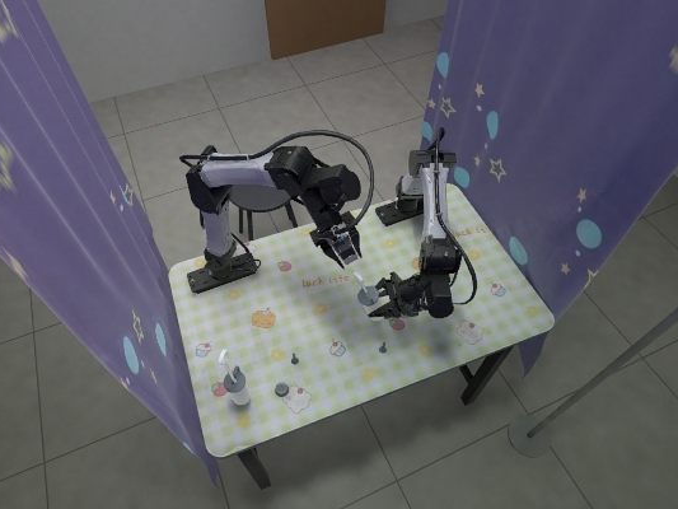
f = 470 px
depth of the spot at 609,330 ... 2.14 m
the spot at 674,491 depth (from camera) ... 1.76 m
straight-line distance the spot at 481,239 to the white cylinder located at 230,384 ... 0.89 m
